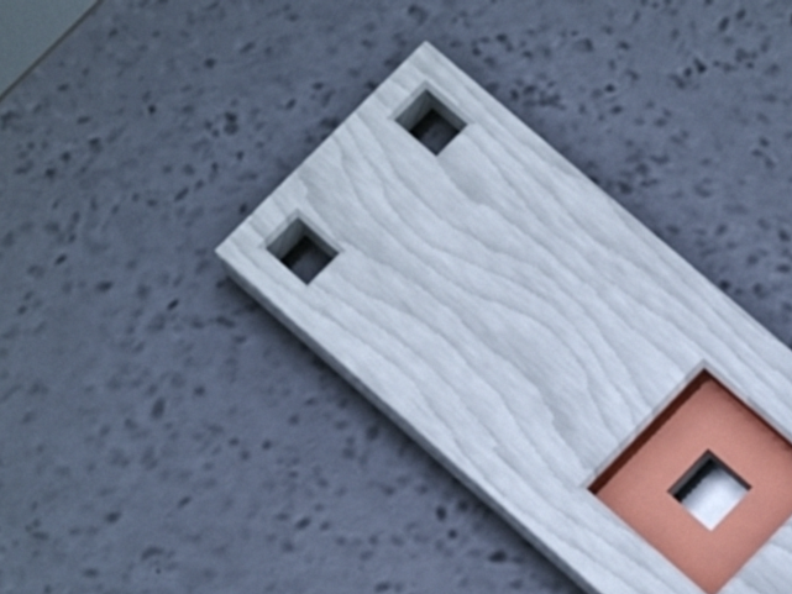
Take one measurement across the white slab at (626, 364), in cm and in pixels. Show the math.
True span: about 5.7 cm
Edges: (496, 512), (704, 277)
Span in pixels = sqrt((704 - 496)^2 + (512 - 277)^2) = 314 px
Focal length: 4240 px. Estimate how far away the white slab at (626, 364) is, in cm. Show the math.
Distance = focal length * true span / span in pixels = 4240 * 5.7 / 314 = 77.0 cm
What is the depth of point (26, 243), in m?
0.79
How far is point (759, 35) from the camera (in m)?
0.79
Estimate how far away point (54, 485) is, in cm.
77.8
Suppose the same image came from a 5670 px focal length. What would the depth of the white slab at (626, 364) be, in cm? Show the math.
Distance = focal length * true span / span in pixels = 5670 * 5.7 / 314 = 102.9 cm
